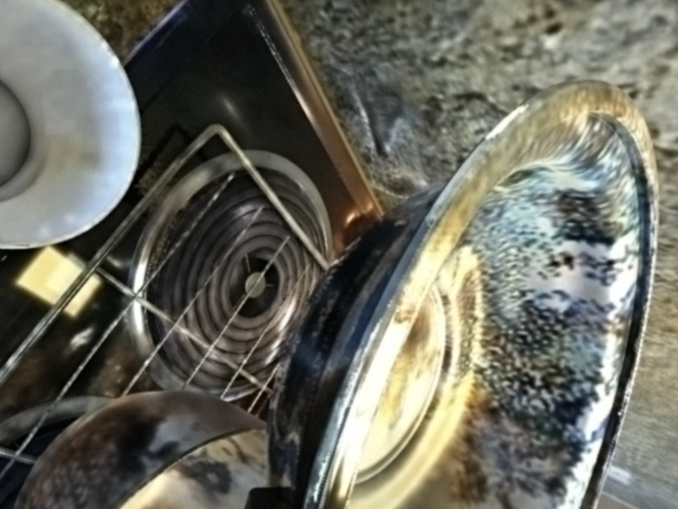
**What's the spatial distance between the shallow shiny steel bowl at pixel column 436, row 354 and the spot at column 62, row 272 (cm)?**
23.9 centimetres

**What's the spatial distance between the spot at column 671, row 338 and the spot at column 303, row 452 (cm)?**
50.9 centimetres

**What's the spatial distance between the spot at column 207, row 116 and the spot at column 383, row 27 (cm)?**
15.2 centimetres

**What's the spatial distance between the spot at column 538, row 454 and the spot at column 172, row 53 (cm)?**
33.5 centimetres

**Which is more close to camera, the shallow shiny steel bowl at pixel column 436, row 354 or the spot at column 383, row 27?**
the shallow shiny steel bowl at pixel column 436, row 354

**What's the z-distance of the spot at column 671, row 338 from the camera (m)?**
0.496 metres

